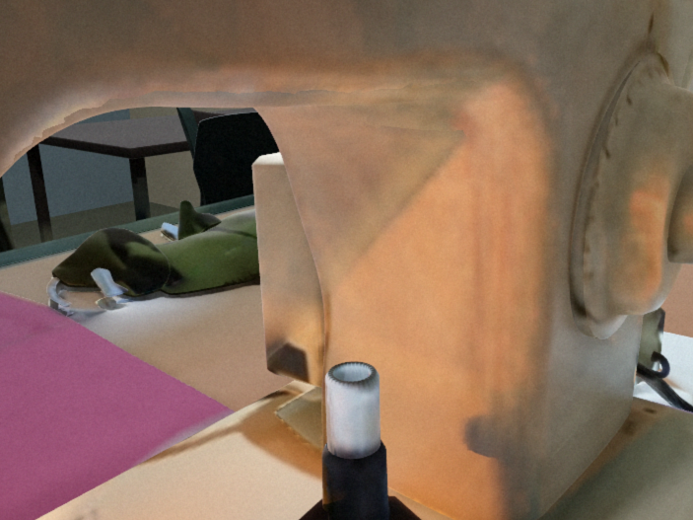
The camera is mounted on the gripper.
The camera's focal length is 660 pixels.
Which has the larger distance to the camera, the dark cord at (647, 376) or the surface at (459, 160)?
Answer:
The dark cord at (647, 376)
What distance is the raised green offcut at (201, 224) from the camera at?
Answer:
About 80.4 cm
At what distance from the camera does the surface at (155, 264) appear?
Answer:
About 66.9 cm
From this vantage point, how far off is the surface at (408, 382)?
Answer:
About 20.3 cm
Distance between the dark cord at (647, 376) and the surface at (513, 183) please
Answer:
About 15.7 cm
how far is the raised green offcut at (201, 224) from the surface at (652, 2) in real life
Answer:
About 68.1 cm
